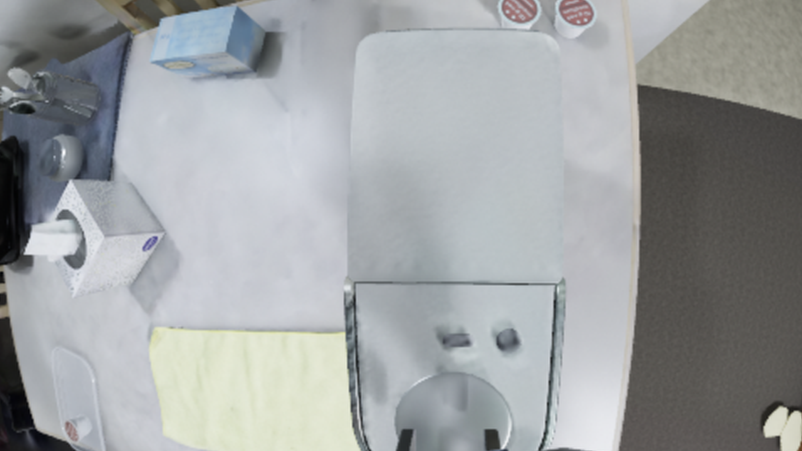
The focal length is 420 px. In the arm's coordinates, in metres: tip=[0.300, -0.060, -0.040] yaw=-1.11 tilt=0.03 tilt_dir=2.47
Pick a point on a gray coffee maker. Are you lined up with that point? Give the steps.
Gray coffee maker: pixel (440, 118)
Spot straight below the gripper: (451, 427)
Offset right in the image ≈ -0.006 m
Offset up in the image ≈ 0.159 m
Image right, in the arm's axes = (cos(yaw), sin(yaw)) = (cos(-1.11), sin(-1.11)) = (0.445, -0.896)
Image up, in the arm's axes = (-sin(yaw), cos(yaw)) = (0.896, 0.445)
Move = offset right × image right + offset up × image up = -0.006 × (0.445, -0.896) + 0.159 × (0.896, 0.445) = (0.140, 0.076) m
New position = tip + move = (0.300, -0.060) + (0.140, 0.076) = (0.440, 0.016) m
Distance to move = √(0.140² + 0.076²) = 0.159 m
Lined up (within 0.02 m)? 0.159 ≥ 0.02, so no
